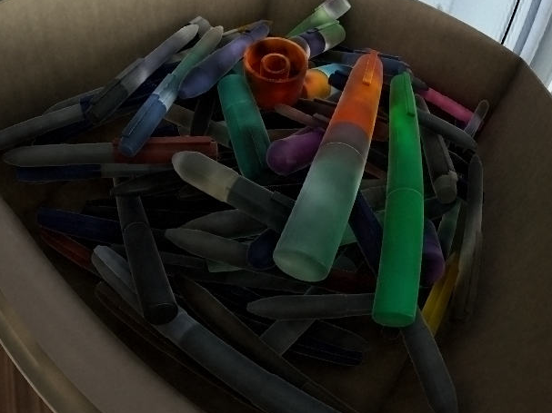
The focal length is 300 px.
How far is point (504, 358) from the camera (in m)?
0.048
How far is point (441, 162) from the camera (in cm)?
9.9
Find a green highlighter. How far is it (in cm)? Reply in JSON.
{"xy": [397, 246], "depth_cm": 6.4}
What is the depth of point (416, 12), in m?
0.154
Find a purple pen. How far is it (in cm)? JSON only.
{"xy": [225, 56], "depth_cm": 12.1}
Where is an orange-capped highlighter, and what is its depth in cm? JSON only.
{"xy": [336, 161], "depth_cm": 7.4}
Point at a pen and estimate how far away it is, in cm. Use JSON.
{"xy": [258, 370], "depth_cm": 6.8}
